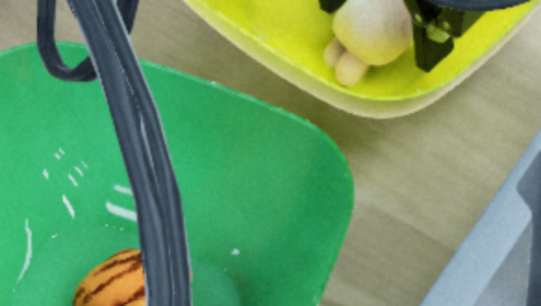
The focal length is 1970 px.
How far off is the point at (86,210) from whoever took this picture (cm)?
95.6cm
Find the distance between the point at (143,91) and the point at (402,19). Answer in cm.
65.4cm
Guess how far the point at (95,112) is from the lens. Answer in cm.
93.8cm
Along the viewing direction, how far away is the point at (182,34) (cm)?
102.4cm
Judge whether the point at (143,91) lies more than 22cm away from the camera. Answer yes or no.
yes
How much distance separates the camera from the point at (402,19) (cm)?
98.7cm
